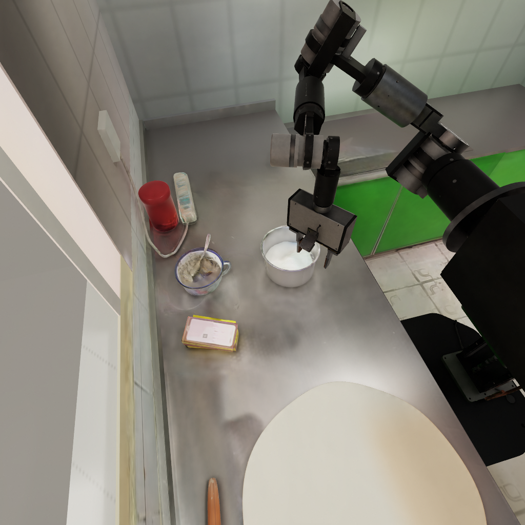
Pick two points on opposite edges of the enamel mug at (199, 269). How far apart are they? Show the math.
Real size ≈ 13.3 cm
Endpoints: (185, 289), (214, 250)
Apparent size = √((214 - 185)² + (289 - 250)²) = 49 px
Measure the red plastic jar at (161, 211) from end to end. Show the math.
Real size ≈ 15.8 cm
Endpoints: (150, 181), (169, 230)
Apparent size = √((169 - 150)² + (230 - 181)²) = 53 px
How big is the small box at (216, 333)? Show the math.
Real size ≈ 12.0 cm
Endpoints: (184, 329), (235, 336)
Apparent size = √((235 - 184)² + (336 - 329)²) = 51 px
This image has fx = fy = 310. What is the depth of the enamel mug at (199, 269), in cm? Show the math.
Depth = focal length × real size / apparent size = 310 × 13.3 / 49 = 84.1 cm
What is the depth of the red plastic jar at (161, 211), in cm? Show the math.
Depth = focal length × real size / apparent size = 310 × 15.8 / 53 = 92.4 cm
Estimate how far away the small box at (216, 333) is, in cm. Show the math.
Depth = focal length × real size / apparent size = 310 × 12.0 / 51 = 72.9 cm
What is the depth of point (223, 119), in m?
1.392
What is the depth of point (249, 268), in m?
0.896
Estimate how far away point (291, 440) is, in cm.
63.2
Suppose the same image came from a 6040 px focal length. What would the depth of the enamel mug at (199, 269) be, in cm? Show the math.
Depth = focal length × real size / apparent size = 6040 × 13.3 / 49 = 1639.4 cm
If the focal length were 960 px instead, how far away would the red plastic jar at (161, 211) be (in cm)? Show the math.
Depth = focal length × real size / apparent size = 960 × 15.8 / 53 = 286.2 cm
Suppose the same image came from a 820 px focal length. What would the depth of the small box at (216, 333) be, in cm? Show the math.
Depth = focal length × real size / apparent size = 820 × 12.0 / 51 = 192.9 cm
